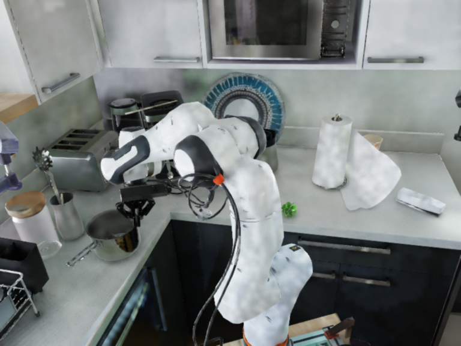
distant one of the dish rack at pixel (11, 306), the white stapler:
white stapler
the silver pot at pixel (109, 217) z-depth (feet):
4
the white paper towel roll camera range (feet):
5
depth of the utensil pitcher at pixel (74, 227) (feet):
4
